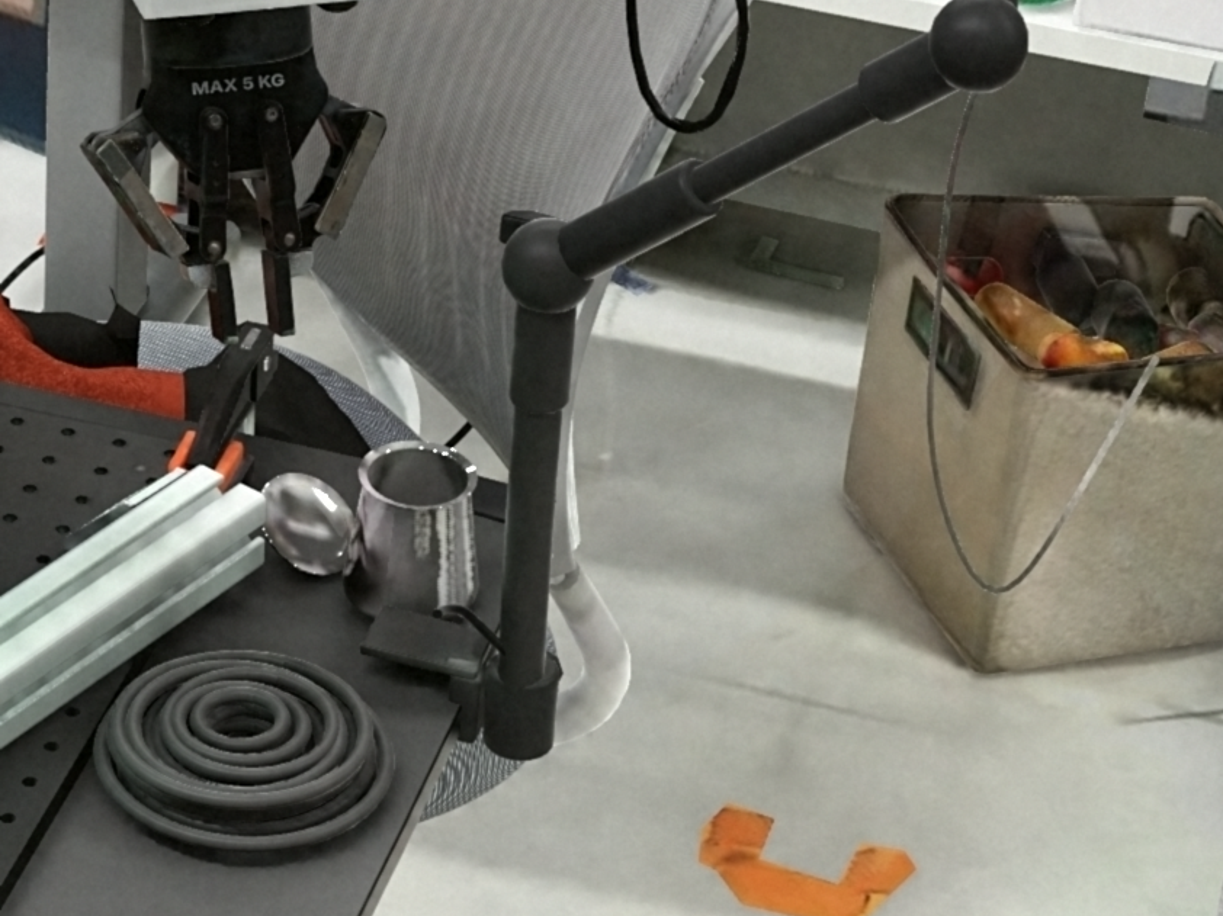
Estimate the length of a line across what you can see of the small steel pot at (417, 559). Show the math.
True size ≈ 5.4 cm
Opposite edges: (353, 531), (473, 529)
Size in the image = √((473 − 353)² + (531 − 529)²) = 120 px
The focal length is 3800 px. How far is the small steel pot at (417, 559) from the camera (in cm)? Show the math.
Distance = focal length × true size ÷ size in the image = 3800 × 5.4 ÷ 120 = 171.0 cm
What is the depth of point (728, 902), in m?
2.824
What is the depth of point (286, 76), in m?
1.677
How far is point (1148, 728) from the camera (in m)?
3.066
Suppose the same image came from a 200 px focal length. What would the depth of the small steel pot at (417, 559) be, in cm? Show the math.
Distance = focal length × true size ÷ size in the image = 200 × 5.4 ÷ 120 = 9.0 cm
